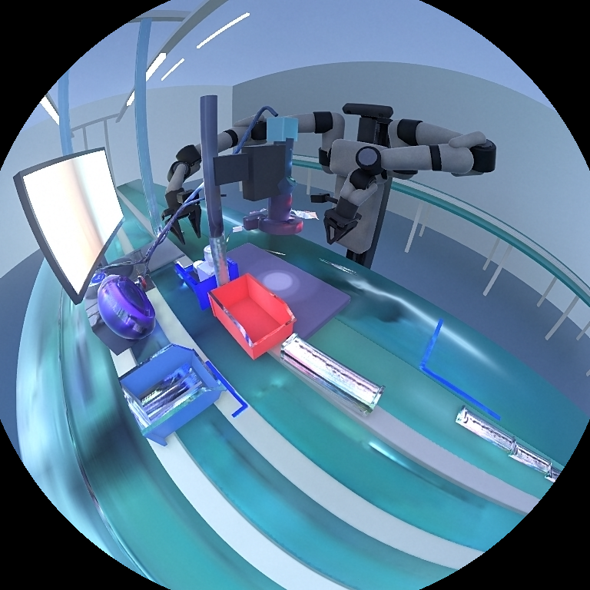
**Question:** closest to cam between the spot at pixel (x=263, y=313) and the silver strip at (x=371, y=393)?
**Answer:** the silver strip at (x=371, y=393)

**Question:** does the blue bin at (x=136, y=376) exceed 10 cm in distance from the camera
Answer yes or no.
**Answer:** yes

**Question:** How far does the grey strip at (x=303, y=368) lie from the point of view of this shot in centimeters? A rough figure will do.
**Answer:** 36 cm

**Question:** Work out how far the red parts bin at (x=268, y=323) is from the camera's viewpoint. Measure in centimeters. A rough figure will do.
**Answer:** 47 cm

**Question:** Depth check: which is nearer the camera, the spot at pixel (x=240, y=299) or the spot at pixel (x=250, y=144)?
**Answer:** the spot at pixel (x=240, y=299)

